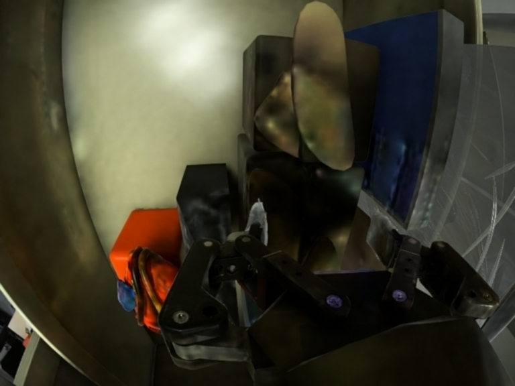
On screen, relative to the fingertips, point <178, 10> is higher.
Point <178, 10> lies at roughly 17 centimetres from the camera.
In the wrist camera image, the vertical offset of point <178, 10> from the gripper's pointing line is 19 centimetres up.
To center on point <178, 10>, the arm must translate left.
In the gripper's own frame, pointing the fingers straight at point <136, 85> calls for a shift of 17 centimetres left and 11 centimetres up.
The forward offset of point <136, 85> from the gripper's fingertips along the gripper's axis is 6 centimetres.
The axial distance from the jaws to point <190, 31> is 6 centimetres.
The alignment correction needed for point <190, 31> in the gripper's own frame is 11 centimetres left and 16 centimetres up.
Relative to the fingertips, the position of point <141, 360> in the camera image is lower.
